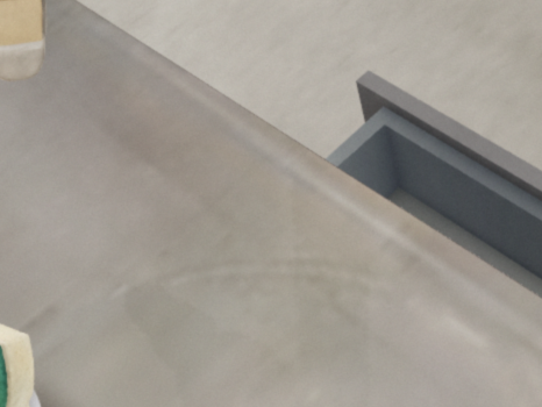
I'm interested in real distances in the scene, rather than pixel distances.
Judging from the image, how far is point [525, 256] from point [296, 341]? Around 0.616m.
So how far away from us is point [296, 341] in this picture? Around 0.838m.
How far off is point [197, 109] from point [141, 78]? Around 0.057m.
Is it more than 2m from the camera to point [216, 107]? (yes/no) No.
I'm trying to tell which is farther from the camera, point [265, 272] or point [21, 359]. Point [265, 272].
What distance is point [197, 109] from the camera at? Around 0.971m.
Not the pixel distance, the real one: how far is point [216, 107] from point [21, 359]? Around 0.279m.
